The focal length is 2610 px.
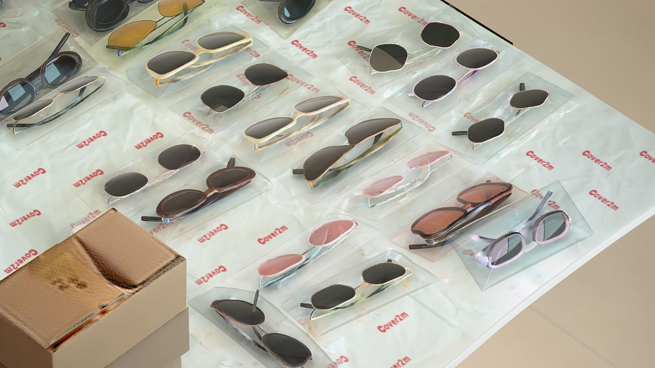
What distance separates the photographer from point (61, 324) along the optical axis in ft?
8.245

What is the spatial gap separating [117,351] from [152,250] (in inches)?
4.23

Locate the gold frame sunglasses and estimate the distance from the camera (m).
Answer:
(386,130), 2.987 m

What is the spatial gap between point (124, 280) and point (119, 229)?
0.238 ft

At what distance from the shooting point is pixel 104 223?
262.1 centimetres

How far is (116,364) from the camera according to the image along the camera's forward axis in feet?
8.489

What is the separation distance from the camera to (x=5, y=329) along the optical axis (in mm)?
2530

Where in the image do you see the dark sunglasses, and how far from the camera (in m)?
[276, 335], 2.754 m

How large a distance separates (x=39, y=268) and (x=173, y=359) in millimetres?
183

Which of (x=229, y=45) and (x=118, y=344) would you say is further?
(x=229, y=45)

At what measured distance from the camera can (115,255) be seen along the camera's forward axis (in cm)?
258.8

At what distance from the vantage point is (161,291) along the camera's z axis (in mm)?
2580

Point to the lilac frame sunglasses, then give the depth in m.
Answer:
(522, 223), 2.859 m

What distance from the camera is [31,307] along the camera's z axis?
8.302 feet

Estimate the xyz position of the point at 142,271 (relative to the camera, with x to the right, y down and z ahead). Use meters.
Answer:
(-0.183, 0.087, 2.573)

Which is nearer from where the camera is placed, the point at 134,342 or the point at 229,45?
the point at 134,342

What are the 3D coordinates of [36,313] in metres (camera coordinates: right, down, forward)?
(-0.282, 0.125, 2.525)

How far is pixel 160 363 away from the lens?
8.679 ft

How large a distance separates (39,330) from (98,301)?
68mm
